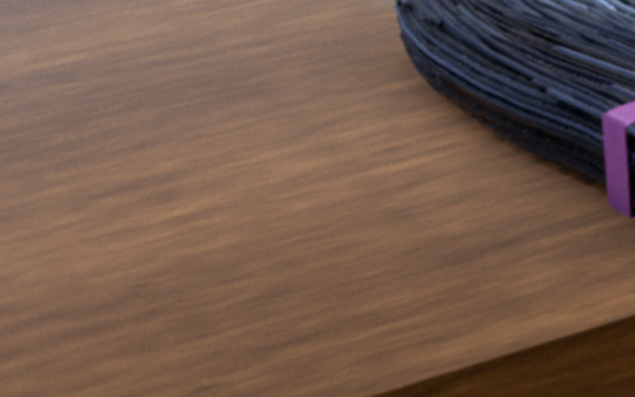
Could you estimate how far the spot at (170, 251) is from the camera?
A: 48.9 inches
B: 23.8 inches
B
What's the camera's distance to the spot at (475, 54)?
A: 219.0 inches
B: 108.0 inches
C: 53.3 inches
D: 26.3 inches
D
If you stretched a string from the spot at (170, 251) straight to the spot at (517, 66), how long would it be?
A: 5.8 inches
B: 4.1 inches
A
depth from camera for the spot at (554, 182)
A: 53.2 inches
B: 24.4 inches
B
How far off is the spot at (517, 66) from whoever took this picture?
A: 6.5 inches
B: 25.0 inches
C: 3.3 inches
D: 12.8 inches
B
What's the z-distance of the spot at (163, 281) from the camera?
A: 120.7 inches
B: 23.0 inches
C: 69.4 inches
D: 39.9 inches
B
